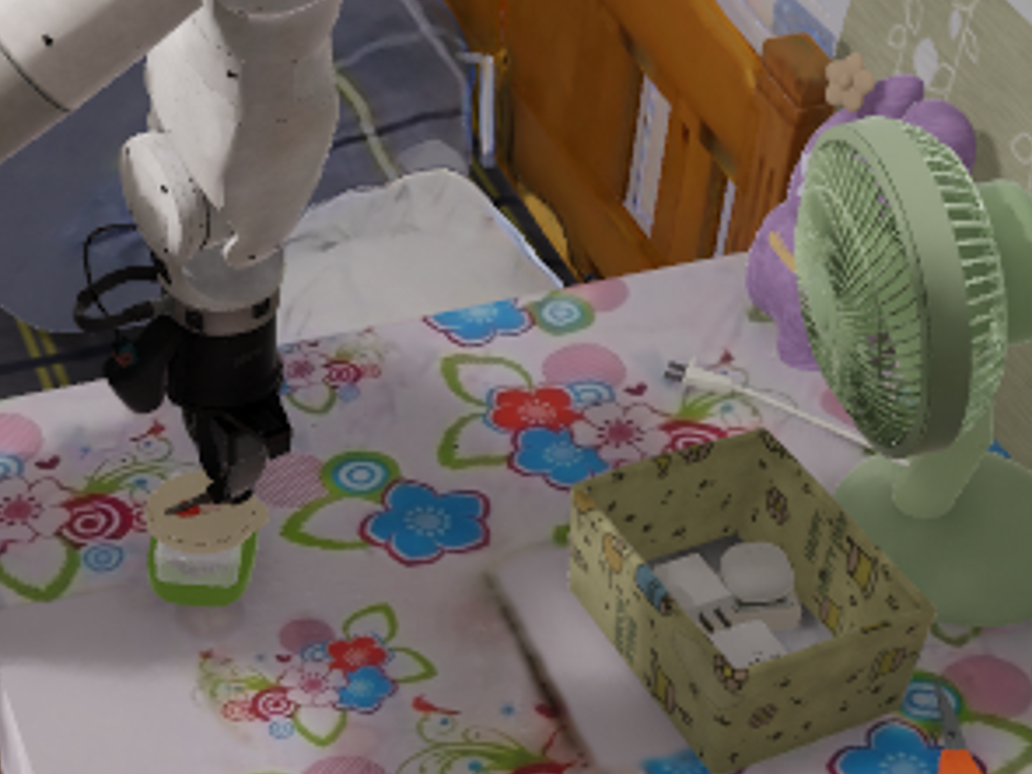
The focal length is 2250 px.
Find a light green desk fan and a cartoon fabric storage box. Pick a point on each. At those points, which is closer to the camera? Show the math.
Light green desk fan: pixel (946, 267), depth ≈ 138.5 cm
Cartoon fabric storage box: pixel (708, 499), depth ≈ 160.1 cm
Depths: 138.5 < 160.1
Closer: light green desk fan
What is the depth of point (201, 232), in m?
1.327
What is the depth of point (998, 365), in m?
1.434
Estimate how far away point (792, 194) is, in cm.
176.4
